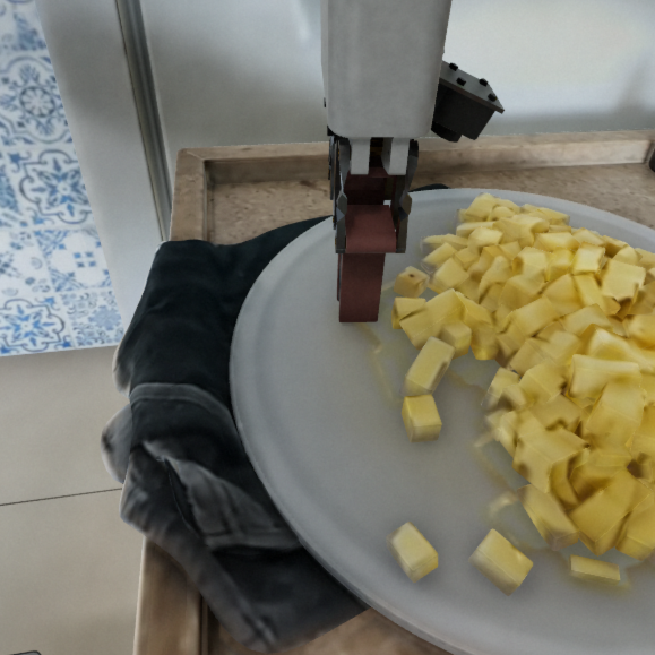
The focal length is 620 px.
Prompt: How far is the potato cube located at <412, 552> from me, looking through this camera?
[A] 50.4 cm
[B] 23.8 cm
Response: B

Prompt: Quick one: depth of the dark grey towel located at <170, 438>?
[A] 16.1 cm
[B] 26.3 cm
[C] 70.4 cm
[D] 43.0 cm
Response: B

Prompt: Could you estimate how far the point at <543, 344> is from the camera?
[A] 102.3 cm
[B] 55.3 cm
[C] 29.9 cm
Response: C

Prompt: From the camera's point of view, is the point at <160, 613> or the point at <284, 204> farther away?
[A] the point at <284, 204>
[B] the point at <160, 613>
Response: A

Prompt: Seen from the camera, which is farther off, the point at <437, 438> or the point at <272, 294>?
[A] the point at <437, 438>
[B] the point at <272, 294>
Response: B

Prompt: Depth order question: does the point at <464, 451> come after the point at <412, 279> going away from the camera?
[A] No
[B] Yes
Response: A

